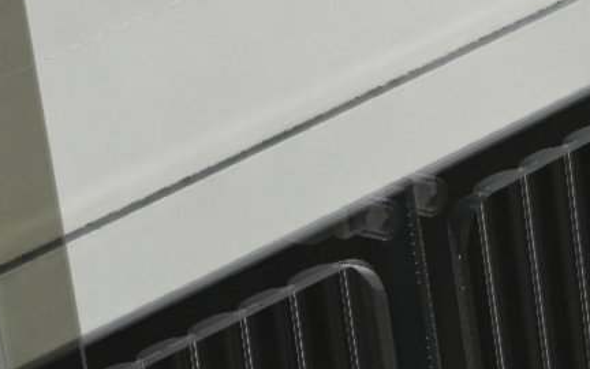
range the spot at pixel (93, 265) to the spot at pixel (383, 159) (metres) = 0.065
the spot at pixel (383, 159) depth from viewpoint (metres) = 0.840
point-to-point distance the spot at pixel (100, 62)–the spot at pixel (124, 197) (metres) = 0.023
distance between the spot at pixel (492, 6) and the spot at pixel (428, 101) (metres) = 0.021
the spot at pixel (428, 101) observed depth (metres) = 0.845
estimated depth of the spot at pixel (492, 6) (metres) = 0.853
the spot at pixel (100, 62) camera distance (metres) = 0.792
